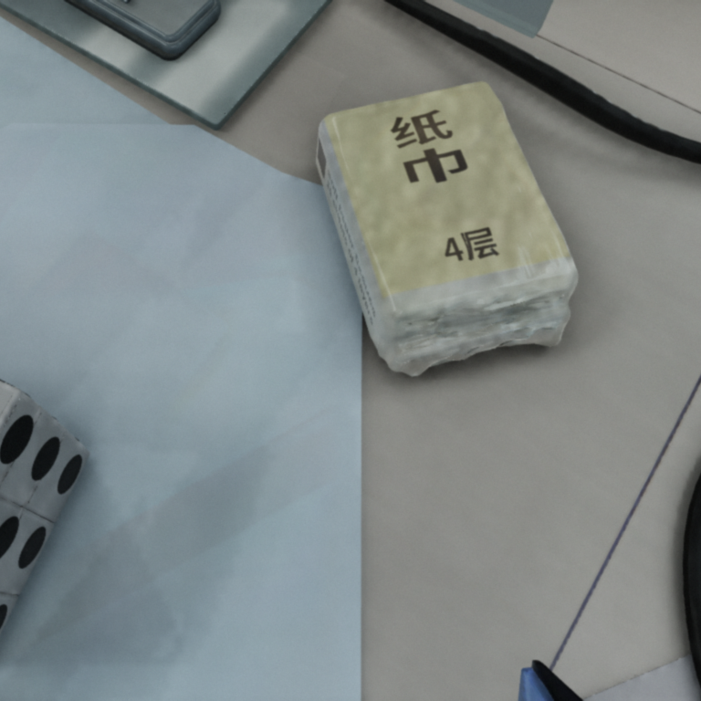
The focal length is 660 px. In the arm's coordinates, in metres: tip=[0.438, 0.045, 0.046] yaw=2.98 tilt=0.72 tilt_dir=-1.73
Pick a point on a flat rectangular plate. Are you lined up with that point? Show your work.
Flat rectangular plate: pixel (213, 96)
Going straight down, the gripper lands at: (256, 668)
Error right in the image ≈ -0.009 m
Error up in the image ≈ 0.188 m
Image right, in the arm's axes = (cos(yaw), sin(yaw)) = (cos(2.98), sin(2.98)) = (-0.987, 0.161)
Image up, in the arm's axes = (-sin(yaw), cos(yaw)) = (-0.161, -0.987)
Move = error right · image right + error up · image up = -0.009 · (-0.987, 0.161) + 0.188 · (-0.161, -0.987) = (-0.021, -0.187) m
New position = tip + move = (0.438, 0.045) + (-0.021, -0.187) = (0.417, -0.142) m
Length of the move = √((-0.021)² + (-0.187)²) = 0.188 m
Lined up (within 0.02 m)? 0.188 ≥ 0.02, so no
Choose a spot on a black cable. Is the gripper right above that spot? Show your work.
Black cable: pixel (647, 130)
Going straight down, the gripper lands at: (256, 668)
Error right in the image ≈ 0.135 m
Error up in the image ≈ 0.156 m
Image right, in the arm's axes = (cos(yaw), sin(yaw)) = (cos(2.98), sin(2.98)) = (-0.987, 0.161)
Image up, in the arm's axes = (-sin(yaw), cos(yaw)) = (-0.161, -0.987)
Move = error right · image right + error up · image up = 0.135 · (-0.987, 0.161) + 0.156 · (-0.161, -0.987) = (-0.158, -0.132) m
New position = tip + move = (0.438, 0.045) + (-0.158, -0.132) = (0.280, -0.087) m
Length of the move = √((-0.158)² + (-0.132)²) = 0.206 m
Lined up (within 0.02 m)? 0.206 ≥ 0.02, so no
